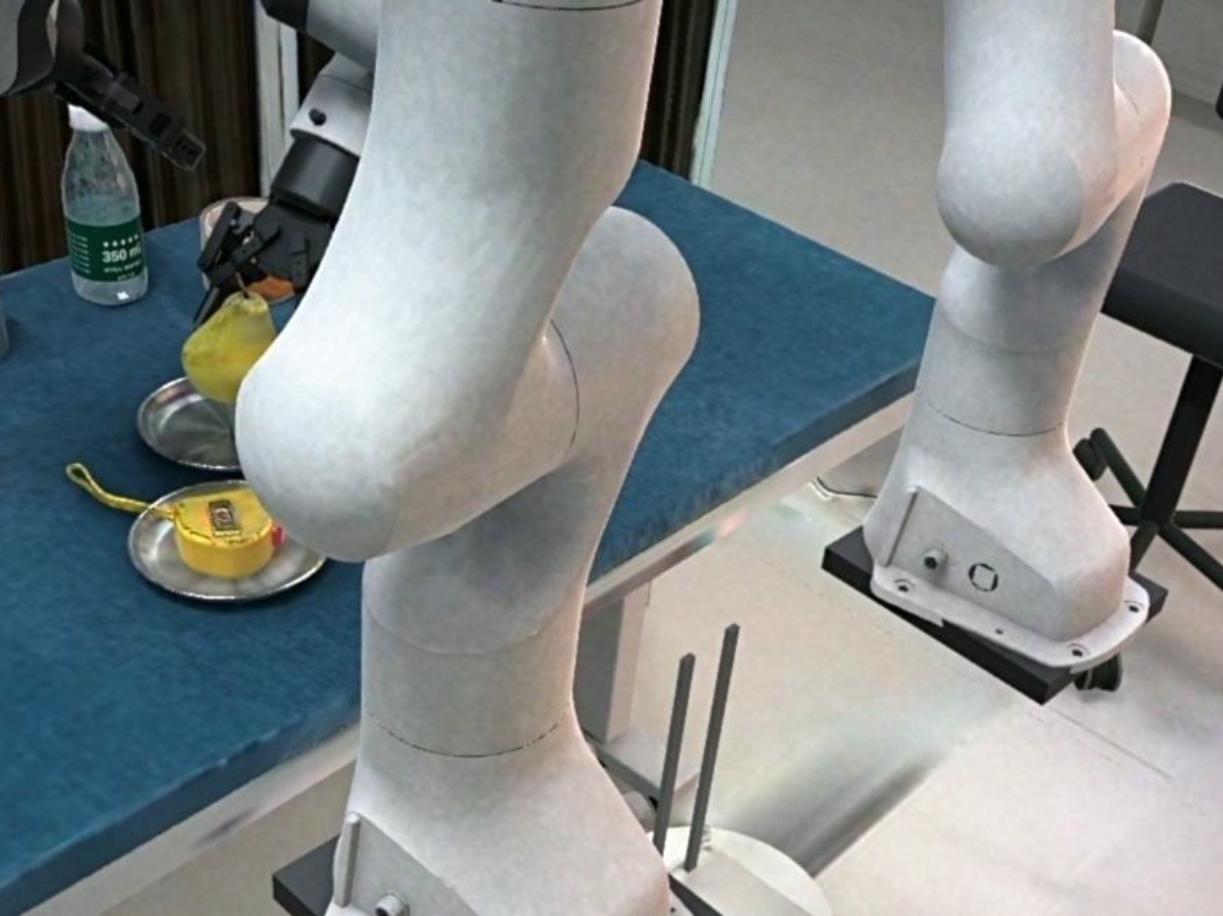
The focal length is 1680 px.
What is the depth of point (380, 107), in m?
0.67
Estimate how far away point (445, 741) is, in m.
0.84
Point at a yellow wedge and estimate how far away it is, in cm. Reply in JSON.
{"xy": [227, 520], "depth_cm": 117.0}
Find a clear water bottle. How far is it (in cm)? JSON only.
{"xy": [96, 210], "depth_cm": 139.3}
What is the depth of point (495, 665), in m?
0.81
